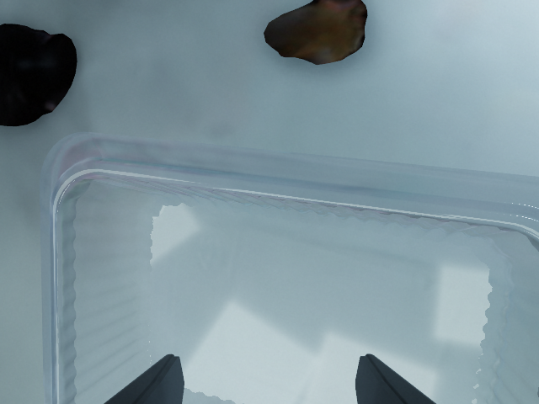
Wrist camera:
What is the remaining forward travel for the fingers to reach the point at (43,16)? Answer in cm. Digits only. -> 16.9
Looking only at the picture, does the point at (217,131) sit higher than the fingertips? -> yes
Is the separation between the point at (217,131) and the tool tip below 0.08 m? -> no
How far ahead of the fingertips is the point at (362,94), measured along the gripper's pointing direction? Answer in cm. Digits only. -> 10.6
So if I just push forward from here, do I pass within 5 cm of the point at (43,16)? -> no
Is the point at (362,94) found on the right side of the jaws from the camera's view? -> yes
